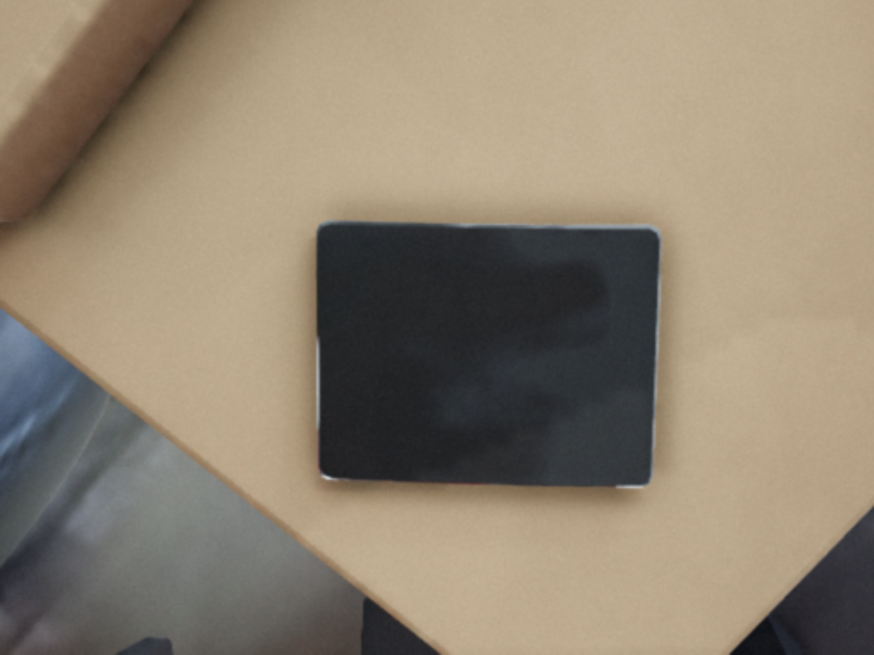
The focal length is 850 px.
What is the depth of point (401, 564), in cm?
19.2
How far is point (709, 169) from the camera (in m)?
0.177
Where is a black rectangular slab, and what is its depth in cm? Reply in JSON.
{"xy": [437, 401], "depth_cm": 18.0}
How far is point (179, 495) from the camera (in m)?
1.117
